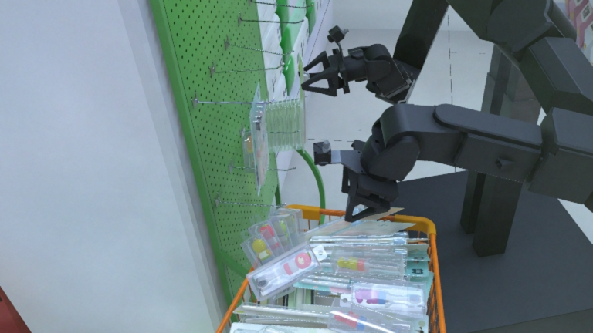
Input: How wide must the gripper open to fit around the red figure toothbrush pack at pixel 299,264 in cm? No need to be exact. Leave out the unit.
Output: 6
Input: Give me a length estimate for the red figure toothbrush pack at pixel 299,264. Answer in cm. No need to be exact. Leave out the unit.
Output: 14
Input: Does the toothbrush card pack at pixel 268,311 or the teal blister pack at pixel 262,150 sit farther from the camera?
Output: teal blister pack
